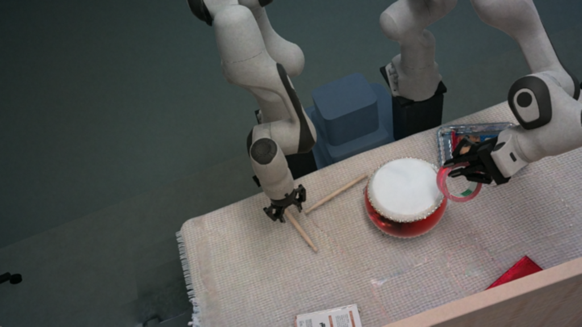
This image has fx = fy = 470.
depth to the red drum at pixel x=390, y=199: 1.33 metres.
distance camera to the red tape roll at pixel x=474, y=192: 1.20 metres.
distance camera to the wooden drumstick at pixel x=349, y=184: 1.52 metres.
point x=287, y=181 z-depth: 1.25 metres.
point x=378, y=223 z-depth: 1.36 metres.
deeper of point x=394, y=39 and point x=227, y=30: Point x=394, y=39.
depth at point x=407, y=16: 1.37 metres.
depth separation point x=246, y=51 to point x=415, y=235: 0.27 metres.
